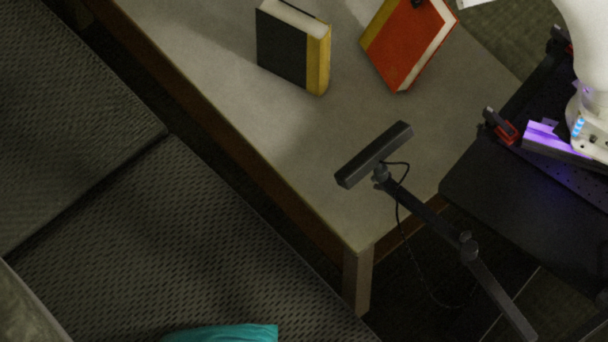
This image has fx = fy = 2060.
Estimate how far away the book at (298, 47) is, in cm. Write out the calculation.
Actual span ~ 18.0 cm
Edge pixels: (255, 25), (329, 63)
Span in pixels = sqrt((329 - 255)**2 + (63 - 25)**2) = 83 px
Distance = focal length * actual span / span in pixels = 2060 * 18.0 / 83 = 446.7 cm
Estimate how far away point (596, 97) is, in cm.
398.2
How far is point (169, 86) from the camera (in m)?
4.878
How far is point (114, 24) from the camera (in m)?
4.952
